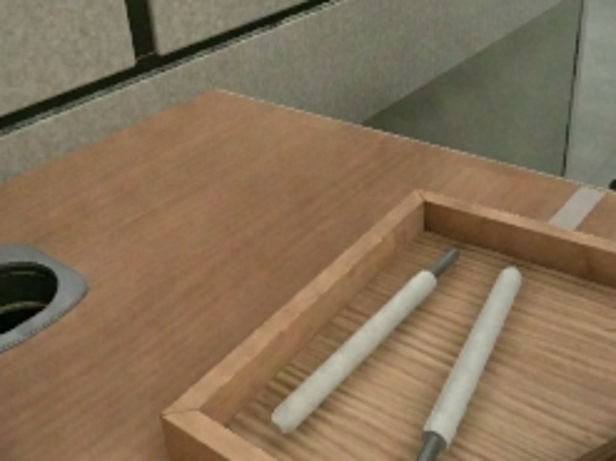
**Question:** I need to know: is the surface at (51, 282) nearer the camera than the surface at (180, 21) is? Write 1 for yes and 0 for no.
**Answer:** 1

**Question:** Estimate the depth separation of the surface at (265, 180) relative to the surface at (470, 230). Use meters. Leave out the unit.
**Answer:** 0.083

**Question:** distance camera the surface at (437, 205)
Use meters. Leave out the unit.
**Answer:** 0.300

**Question:** What distance is the surface at (397, 250) from the camera at? Use meters. Leave out the unit.
**Answer:** 0.295

**Question:** need distance the surface at (51, 282) to the surface at (1, 444)
Use meters. Leave out the unit.
**Answer:** 0.099

**Question:** what is distance between the surface at (437, 205) and the surface at (470, 230)
Use meters. Leave out the unit.
**Answer:** 0.017

**Question:** Measure how far the surface at (397, 250) and the surface at (265, 180) are from each other. Use meters. Leave out the unit.
**Answer:** 0.111

**Question:** Is the surface at (1, 444) less than 0.5 m out from the lens? Write 1 for yes and 0 for no.
**Answer:** 1

